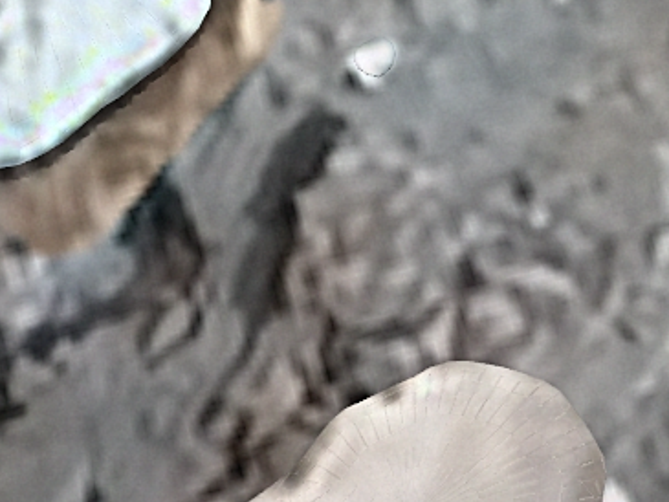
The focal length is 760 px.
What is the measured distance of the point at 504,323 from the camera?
0.201 m

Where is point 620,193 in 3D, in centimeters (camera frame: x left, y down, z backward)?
(-8.5, -1.7, -22.3)

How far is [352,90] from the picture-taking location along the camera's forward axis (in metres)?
0.227

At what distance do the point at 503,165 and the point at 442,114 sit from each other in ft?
0.078

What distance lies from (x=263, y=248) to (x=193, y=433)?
5.4cm

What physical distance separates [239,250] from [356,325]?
4.0cm

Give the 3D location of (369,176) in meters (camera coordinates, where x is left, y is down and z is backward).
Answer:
(-0.010, -0.020, -0.211)

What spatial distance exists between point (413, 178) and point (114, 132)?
0.294 feet

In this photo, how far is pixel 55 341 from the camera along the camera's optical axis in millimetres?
222

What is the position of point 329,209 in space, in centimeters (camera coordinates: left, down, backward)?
(0.1, -1.1, -20.8)

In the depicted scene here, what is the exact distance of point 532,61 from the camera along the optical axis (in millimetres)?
235

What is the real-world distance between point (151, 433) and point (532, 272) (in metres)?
0.113

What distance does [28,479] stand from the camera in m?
0.210

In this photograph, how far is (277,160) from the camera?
0.217 meters

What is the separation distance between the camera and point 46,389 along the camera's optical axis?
0.220 m

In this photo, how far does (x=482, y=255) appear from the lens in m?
0.209

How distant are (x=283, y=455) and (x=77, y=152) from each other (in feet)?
0.355

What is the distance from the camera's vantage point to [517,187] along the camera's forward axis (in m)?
0.223
